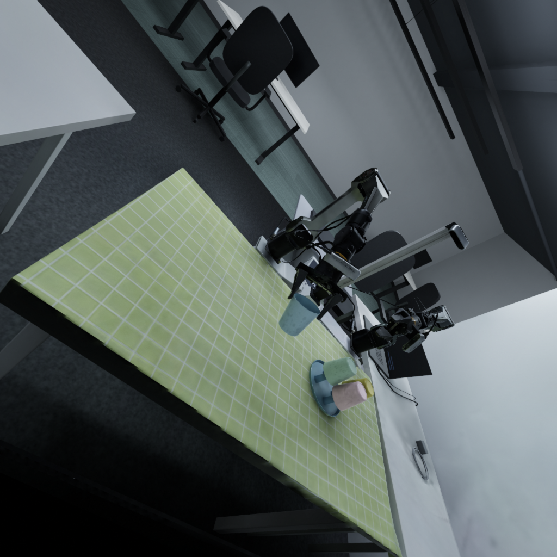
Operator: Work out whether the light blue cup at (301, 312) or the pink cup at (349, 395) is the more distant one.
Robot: The pink cup
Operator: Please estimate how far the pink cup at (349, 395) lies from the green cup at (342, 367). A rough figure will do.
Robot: Roughly 8 cm
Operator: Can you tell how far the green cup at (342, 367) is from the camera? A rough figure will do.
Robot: Roughly 85 cm
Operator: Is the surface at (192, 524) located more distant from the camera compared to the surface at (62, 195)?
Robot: No
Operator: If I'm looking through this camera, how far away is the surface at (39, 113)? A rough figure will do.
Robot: Roughly 56 cm
